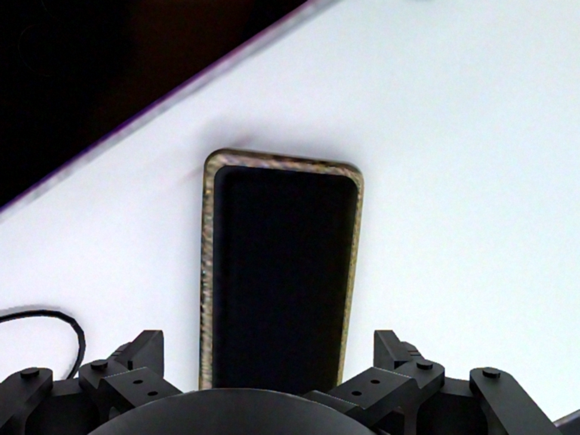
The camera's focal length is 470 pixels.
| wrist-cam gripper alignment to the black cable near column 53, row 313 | 114 mm left / 2 mm up. |
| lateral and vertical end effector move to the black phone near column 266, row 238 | 2 mm left / 44 mm up. |
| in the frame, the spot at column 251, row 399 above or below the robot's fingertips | Below. |
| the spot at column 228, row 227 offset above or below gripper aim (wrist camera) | 49 mm up. |
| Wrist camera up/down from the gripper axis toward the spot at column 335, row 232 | Up. |
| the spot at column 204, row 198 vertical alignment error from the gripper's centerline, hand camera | 62 mm up. |
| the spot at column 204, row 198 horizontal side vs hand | Left. |
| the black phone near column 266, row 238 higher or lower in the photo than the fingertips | Higher. |
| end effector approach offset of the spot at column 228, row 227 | 25 mm. |
